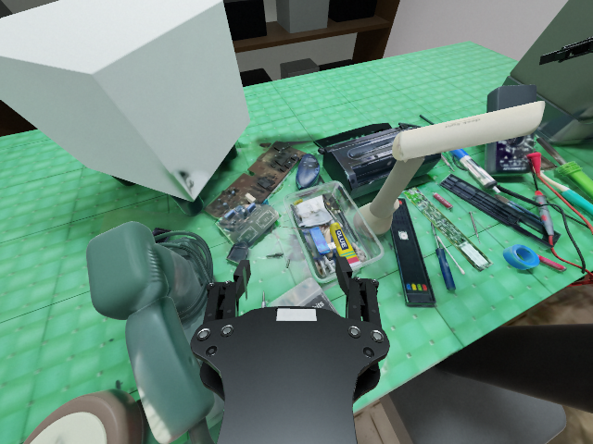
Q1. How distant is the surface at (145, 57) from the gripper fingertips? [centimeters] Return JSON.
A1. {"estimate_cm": 27.8}

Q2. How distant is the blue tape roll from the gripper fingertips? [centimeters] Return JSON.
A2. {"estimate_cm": 43.7}

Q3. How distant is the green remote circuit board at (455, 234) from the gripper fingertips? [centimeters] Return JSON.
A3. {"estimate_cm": 36.4}

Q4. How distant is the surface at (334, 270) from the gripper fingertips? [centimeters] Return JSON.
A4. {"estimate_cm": 15.7}

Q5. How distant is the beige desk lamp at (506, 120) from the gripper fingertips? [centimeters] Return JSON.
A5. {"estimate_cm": 22.8}

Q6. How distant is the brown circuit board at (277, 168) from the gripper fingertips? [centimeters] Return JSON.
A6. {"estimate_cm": 32.8}

